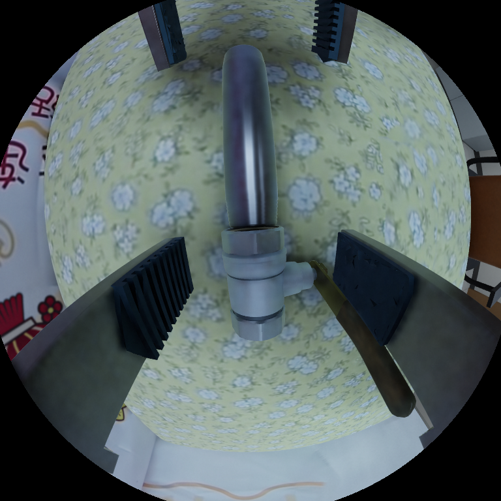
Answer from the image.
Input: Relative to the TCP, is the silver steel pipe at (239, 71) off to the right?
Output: No
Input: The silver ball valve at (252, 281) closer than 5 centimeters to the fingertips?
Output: Yes
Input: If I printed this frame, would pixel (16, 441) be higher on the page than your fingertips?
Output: No
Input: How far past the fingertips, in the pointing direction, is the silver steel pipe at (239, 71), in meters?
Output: 0.042 meters
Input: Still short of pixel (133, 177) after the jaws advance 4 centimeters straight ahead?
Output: Yes
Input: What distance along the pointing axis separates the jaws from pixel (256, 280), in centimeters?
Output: 2.0 centimeters
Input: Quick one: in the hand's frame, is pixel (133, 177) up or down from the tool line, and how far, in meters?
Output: 0.045 meters up
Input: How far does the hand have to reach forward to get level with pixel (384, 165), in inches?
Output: 2.7 inches
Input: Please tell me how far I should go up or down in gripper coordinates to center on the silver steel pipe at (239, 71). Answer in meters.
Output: 0.111 meters up
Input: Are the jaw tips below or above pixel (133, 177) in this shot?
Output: Below
